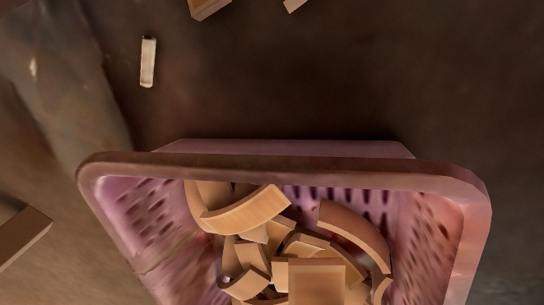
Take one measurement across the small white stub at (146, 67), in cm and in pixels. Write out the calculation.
Real size ≈ 3.4 cm
Edges: (145, 87), (149, 35)
Size in pixels = √((149 − 145)² + (87 − 35)²) = 52 px
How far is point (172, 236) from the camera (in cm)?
21.2
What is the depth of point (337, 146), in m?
0.165
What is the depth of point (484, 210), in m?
0.108
